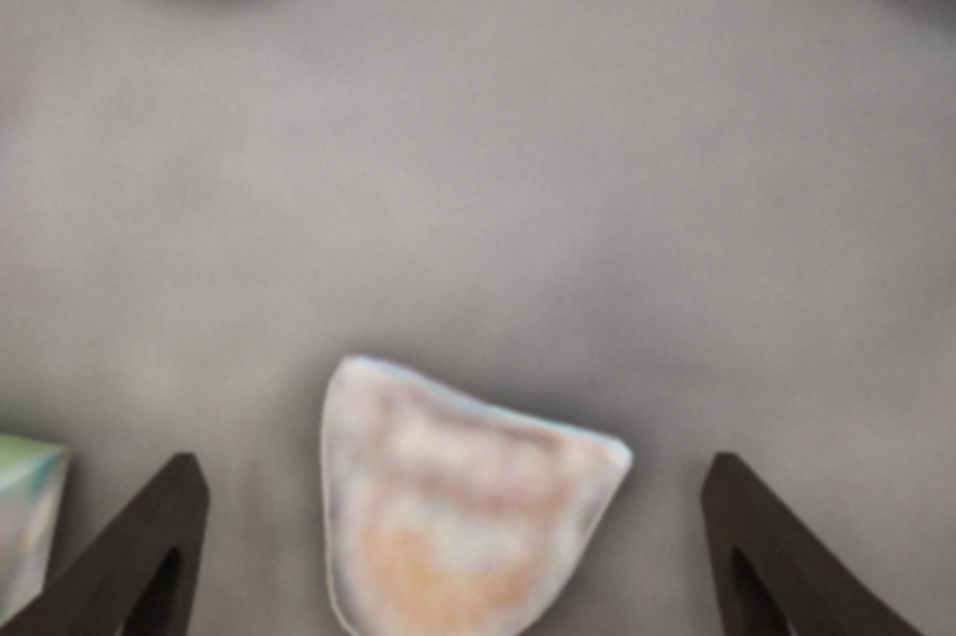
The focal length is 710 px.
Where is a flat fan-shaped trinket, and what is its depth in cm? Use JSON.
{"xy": [494, 503], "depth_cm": 14.9}
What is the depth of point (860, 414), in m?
0.151
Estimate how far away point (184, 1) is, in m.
0.146
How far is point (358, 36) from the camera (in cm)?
14.6
